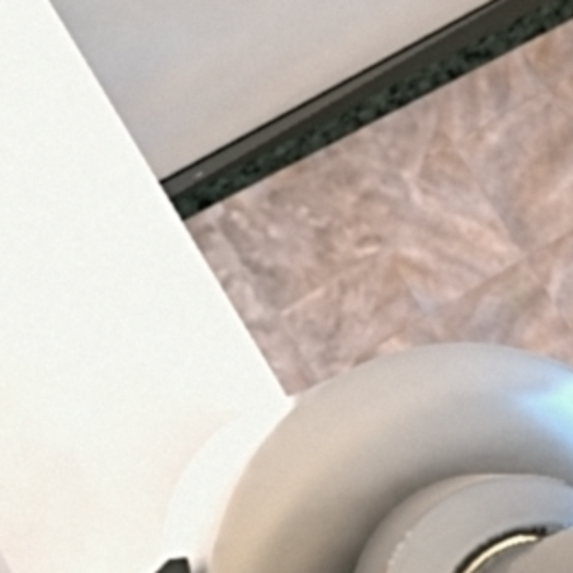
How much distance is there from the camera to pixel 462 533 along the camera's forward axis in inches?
4.42

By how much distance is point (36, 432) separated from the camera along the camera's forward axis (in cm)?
32.1

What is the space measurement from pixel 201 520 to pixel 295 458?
3.2 cm

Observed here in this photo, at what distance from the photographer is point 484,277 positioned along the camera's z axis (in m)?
1.226

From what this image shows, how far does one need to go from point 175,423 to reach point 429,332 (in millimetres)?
902

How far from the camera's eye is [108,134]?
0.336m

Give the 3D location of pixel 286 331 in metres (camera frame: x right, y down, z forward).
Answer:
(-0.001, 0.048, 1.186)

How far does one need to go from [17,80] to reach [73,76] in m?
0.018

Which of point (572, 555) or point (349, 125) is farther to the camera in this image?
point (349, 125)

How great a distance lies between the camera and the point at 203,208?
1.190 meters

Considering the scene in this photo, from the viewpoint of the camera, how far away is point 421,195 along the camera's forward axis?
1228 mm

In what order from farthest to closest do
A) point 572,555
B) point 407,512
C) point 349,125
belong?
point 349,125 → point 407,512 → point 572,555

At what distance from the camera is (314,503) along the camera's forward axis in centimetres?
12.7

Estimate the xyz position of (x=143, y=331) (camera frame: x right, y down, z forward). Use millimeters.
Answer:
(-44, 14, 329)

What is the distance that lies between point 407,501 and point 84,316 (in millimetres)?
215

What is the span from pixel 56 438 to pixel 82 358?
0.082 feet

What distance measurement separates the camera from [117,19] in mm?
588

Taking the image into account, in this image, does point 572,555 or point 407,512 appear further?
point 407,512

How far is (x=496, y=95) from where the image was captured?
1.257 meters

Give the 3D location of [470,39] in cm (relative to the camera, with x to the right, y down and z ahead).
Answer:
(20.7, -27.9, 122.6)

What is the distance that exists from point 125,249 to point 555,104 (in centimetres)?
102.0

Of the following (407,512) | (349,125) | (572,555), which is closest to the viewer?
(572,555)
